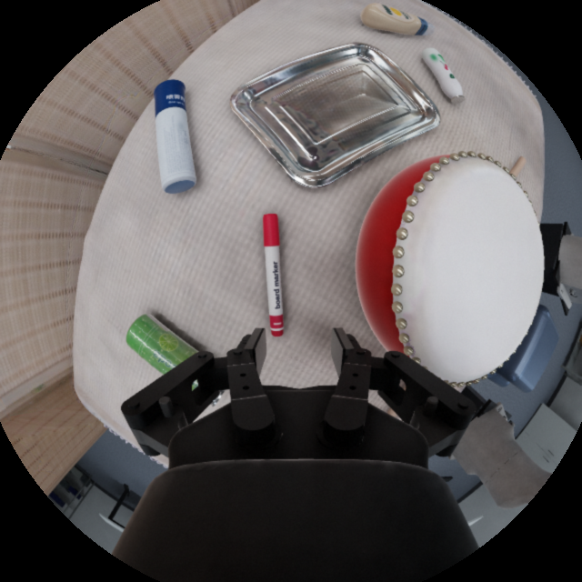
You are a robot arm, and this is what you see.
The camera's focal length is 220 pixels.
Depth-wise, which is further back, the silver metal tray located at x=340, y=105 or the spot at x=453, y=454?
spot at x=453, y=454

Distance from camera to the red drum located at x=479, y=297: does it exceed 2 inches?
Yes

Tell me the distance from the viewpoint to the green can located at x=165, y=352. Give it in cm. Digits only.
23.1

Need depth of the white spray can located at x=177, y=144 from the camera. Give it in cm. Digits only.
19.2

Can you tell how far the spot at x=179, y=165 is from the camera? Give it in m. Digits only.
0.197

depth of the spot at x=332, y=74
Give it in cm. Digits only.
19.9

